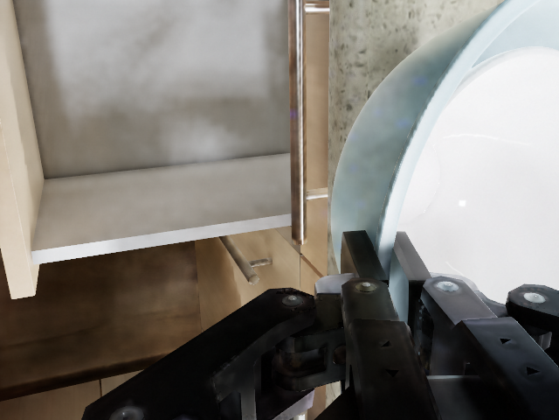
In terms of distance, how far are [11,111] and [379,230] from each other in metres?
0.404

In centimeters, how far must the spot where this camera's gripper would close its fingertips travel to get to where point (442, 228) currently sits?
10.6

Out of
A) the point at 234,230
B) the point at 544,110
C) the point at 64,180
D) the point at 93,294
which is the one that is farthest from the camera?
the point at 93,294

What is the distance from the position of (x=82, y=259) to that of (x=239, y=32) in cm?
69.3

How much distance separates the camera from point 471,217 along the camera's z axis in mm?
269

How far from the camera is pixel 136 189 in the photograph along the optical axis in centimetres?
59.8

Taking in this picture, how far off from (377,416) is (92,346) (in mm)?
1255

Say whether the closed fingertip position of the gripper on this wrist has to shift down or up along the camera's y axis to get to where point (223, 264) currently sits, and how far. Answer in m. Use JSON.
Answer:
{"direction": "down", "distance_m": 0.071}

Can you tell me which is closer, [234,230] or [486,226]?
[486,226]

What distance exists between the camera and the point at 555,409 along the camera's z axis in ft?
0.274

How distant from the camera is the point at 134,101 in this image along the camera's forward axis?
649mm

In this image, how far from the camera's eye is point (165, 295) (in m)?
1.244

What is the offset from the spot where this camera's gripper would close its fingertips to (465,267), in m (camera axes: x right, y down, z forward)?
(0.060, 0.012, 0.086)

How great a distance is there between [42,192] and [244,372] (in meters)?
0.550

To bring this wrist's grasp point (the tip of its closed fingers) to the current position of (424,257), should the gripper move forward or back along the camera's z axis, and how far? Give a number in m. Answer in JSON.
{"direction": "forward", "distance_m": 0.086}

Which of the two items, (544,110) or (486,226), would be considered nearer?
(544,110)

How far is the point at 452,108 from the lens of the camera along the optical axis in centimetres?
23.8

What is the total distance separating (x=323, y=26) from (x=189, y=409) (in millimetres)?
353

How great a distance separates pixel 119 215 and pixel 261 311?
42.8cm

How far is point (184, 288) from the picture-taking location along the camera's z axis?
49.38 inches

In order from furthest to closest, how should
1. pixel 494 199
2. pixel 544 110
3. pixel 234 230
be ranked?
pixel 234 230, pixel 494 199, pixel 544 110

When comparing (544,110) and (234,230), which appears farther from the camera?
(234,230)

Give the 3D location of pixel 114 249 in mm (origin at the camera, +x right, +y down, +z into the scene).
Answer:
(-143, 34, 468)

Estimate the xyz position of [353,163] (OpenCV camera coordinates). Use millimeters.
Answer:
(26, -17, 191)

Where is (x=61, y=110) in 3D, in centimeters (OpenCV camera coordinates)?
(-25.2, -11.5, 62.4)

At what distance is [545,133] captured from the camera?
241mm

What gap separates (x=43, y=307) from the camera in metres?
1.158
